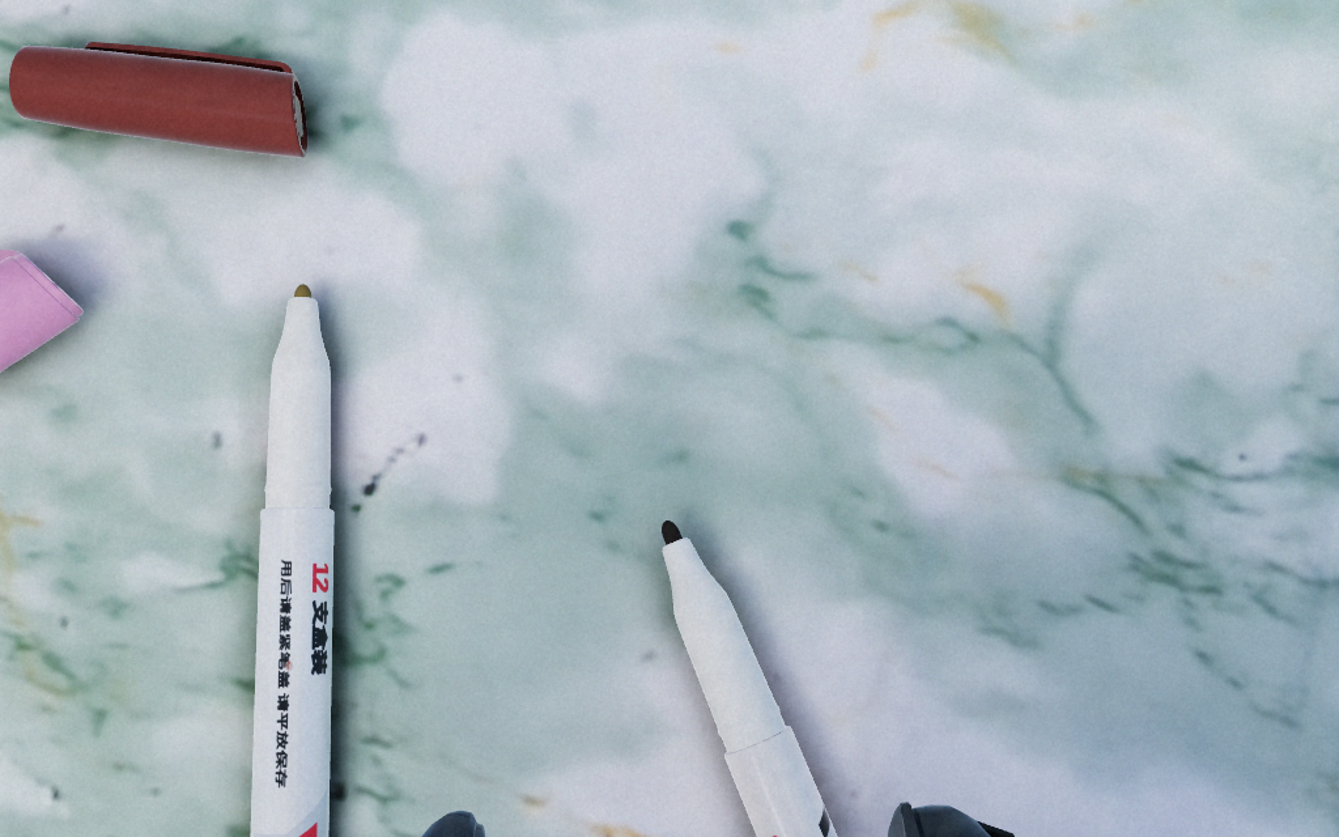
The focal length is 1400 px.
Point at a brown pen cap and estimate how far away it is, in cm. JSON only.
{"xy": [239, 100], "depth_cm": 19.9}
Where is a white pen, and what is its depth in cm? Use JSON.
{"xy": [288, 734], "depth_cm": 18.8}
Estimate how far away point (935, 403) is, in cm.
20.5
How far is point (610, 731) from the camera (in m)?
0.198
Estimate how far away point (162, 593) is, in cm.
20.1
